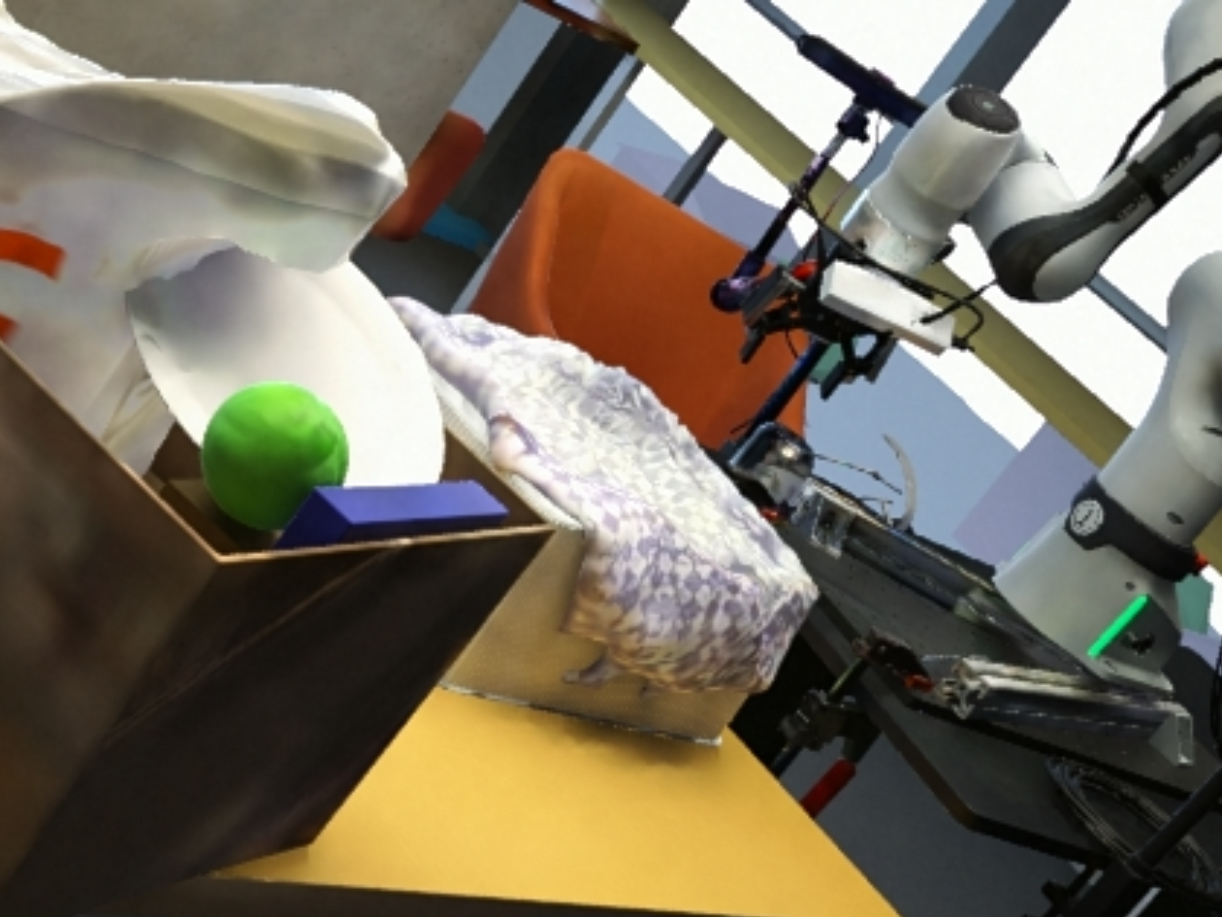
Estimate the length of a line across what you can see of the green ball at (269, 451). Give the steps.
True size ≈ 7.7 cm
Endpoints: (212, 495), (329, 407)
Size in the image = √((329 - 212)² + (495 - 407)²) = 146 px
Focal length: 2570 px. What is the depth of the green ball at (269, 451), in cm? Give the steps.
Depth = focal length × true size / size in the image = 2570 × 7.7 / 146 = 135.5 cm
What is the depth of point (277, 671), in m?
1.359
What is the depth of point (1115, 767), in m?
2.464
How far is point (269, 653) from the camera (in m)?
1.331
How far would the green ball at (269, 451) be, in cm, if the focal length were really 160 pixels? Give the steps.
Depth = focal length × true size / size in the image = 160 × 7.7 / 146 = 8.4 cm
